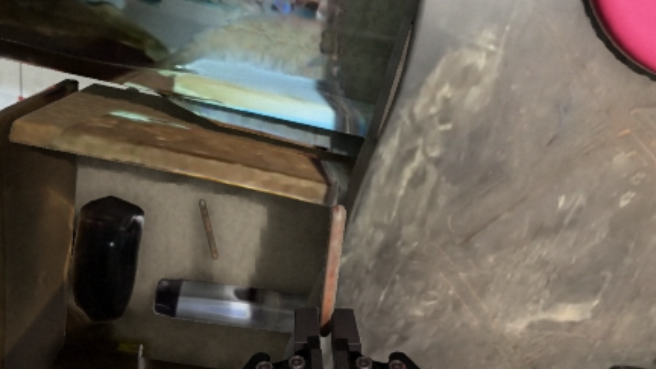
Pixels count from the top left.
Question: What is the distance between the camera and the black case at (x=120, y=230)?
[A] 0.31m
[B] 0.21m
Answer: A

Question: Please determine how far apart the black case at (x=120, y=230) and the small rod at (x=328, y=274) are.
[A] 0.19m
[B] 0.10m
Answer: A

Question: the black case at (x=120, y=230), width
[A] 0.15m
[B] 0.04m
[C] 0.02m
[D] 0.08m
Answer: B

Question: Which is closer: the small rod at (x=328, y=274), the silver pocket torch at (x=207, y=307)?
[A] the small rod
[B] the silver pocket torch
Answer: A

